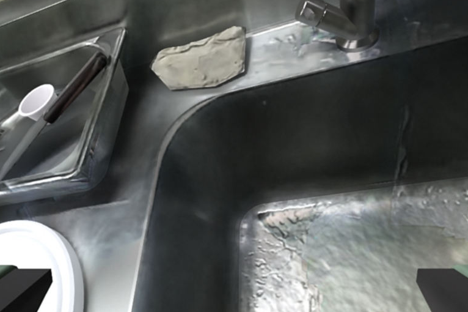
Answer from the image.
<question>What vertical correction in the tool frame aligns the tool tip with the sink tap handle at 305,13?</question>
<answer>Up 15.2 cm.</answer>
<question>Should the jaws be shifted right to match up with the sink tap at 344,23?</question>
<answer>Yes.</answer>
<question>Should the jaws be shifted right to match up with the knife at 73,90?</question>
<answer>No.</answer>
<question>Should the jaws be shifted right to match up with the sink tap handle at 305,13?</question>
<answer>Yes.</answer>
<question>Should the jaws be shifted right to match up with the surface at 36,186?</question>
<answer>No.</answer>
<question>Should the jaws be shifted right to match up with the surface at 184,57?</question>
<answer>No.</answer>
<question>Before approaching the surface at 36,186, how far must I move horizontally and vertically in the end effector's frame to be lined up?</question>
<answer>Left 21.0 cm; down 2.9 cm.</answer>
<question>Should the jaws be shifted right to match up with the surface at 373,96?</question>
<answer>Yes.</answer>
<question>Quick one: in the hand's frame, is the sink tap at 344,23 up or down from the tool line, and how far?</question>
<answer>Up 14.6 cm.</answer>
